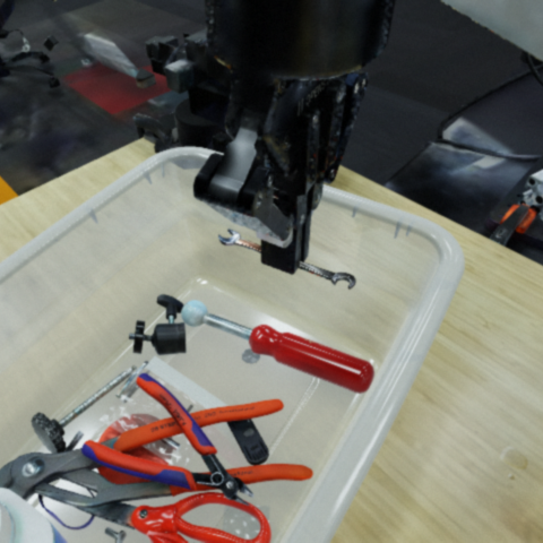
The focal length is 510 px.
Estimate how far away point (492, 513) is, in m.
0.353
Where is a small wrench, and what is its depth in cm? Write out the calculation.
Location: (336, 276)
Endpoints: (299, 266), (355, 283)
Apparent size = √((355 - 299)² + (283 - 266)²) = 59 px
True size ≈ 3.2 cm
Depth = focal length × true size / apparent size = 510 × 3.2 / 59 = 27.7 cm
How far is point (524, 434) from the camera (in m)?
0.390
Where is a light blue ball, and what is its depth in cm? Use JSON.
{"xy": [198, 309], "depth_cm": 47.9}
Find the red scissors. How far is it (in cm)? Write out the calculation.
Location: (164, 525)
Endpoints: (98, 517), (265, 517)
Apparent size = 265 - 98 = 167 px
True size ≈ 11.9 cm
Depth = focal length × true size / apparent size = 510 × 11.9 / 167 = 36.3 cm
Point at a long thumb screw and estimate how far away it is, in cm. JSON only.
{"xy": [51, 436], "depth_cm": 39.1}
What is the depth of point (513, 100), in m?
0.822
